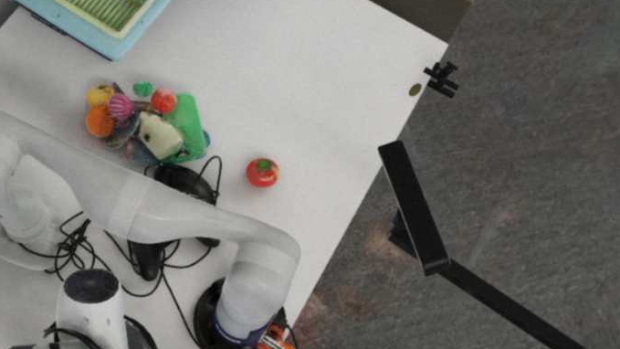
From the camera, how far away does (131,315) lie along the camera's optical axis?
158.4 centimetres

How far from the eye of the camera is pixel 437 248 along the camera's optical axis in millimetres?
1056

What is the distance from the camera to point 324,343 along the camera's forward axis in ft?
7.822

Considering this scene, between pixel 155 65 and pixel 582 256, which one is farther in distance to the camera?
pixel 582 256

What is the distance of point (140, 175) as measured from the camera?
1307mm

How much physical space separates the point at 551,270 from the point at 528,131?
0.441 meters

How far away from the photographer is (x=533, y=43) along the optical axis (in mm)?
2908

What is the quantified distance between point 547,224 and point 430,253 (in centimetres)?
168.6

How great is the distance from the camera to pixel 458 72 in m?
2.810

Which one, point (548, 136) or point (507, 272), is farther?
point (548, 136)

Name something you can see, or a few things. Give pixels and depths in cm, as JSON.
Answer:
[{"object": "red toy tomato", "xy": [259, 171], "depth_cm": 168.8}]

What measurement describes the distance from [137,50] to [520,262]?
131.0cm

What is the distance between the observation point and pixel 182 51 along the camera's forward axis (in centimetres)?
181.5

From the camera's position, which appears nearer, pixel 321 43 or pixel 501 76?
pixel 321 43

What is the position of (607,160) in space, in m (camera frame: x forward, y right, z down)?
(2.777, 0.901, -0.043)

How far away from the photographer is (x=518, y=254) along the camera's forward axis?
8.502ft

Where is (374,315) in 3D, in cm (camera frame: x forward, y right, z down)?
(244.0, 17.2, 37.4)

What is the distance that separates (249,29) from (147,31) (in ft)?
0.667
